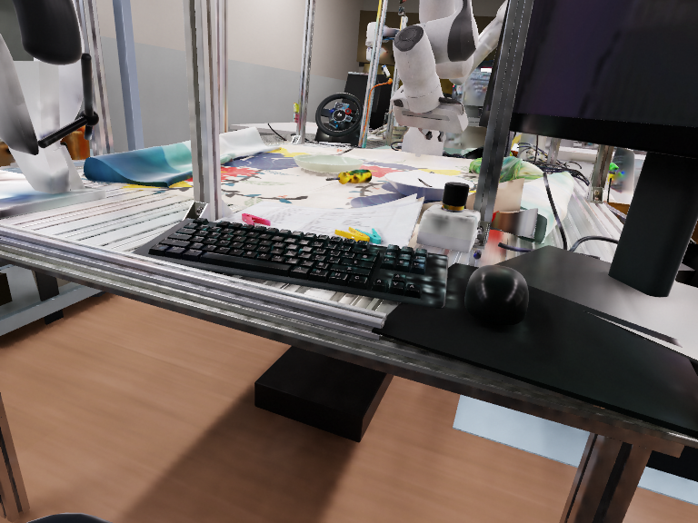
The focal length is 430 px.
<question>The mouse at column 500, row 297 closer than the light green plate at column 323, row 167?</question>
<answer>yes</answer>
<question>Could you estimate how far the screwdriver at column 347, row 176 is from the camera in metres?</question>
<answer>1.011 m</answer>
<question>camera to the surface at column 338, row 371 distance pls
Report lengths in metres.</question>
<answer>1.413 m</answer>
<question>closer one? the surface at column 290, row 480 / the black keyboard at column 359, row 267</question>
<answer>the black keyboard at column 359, row 267</answer>
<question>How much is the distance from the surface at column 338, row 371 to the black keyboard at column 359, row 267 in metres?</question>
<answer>0.992 m</answer>
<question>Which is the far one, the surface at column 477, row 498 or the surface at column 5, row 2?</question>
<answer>the surface at column 5, row 2</answer>
